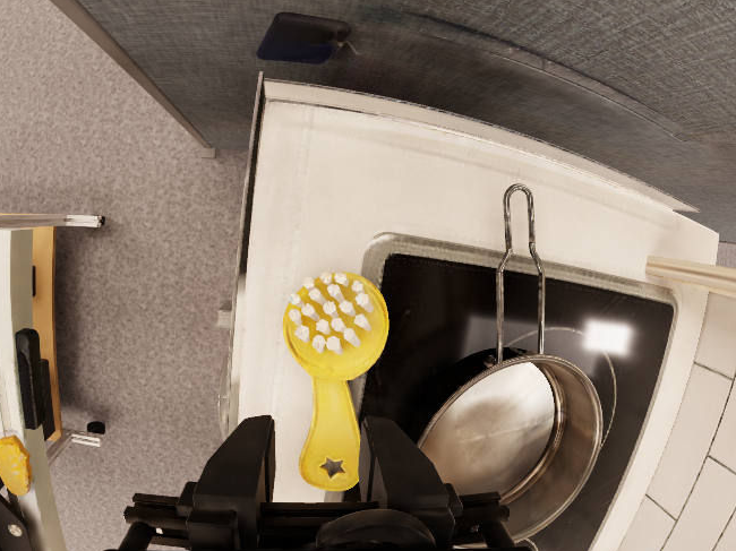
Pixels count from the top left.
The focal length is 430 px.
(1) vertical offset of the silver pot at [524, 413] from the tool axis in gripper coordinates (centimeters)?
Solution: down 1.1
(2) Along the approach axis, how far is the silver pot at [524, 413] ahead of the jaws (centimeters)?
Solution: 4.1
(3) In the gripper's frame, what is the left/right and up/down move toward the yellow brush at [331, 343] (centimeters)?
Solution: right 0.5 / up 3.3
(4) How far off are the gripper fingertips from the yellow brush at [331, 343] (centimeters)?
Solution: 3.6
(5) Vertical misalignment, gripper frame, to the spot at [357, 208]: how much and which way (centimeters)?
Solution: up 8.1
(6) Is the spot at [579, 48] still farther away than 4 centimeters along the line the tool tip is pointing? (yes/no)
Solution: Yes.
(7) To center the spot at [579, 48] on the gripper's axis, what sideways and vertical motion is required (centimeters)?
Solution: right 15.1 / up 18.6
